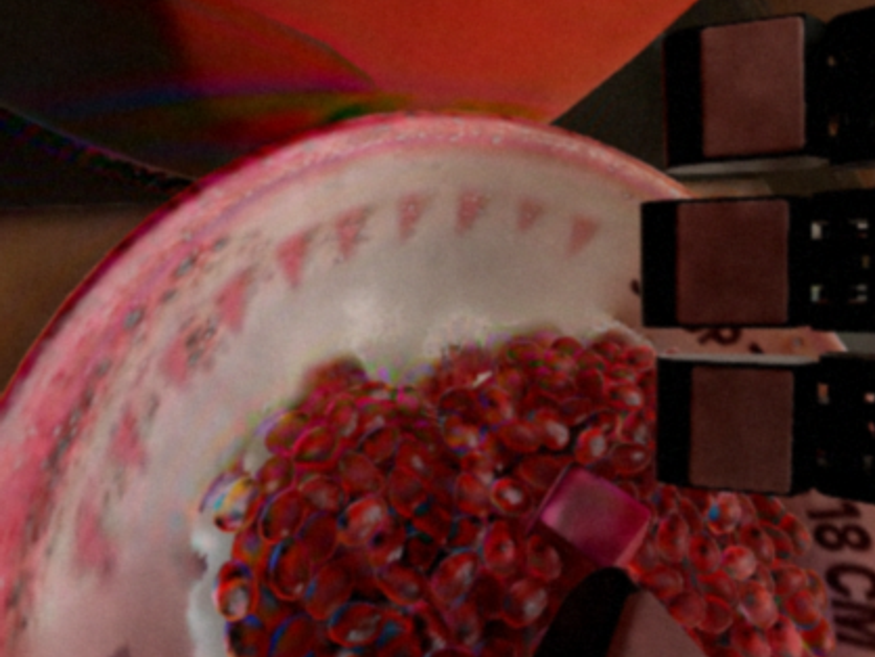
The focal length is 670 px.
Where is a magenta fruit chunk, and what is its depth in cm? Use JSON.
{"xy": [578, 519], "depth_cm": 12.9}
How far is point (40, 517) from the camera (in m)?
0.081
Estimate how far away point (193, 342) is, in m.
0.112
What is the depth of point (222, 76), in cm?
12.3
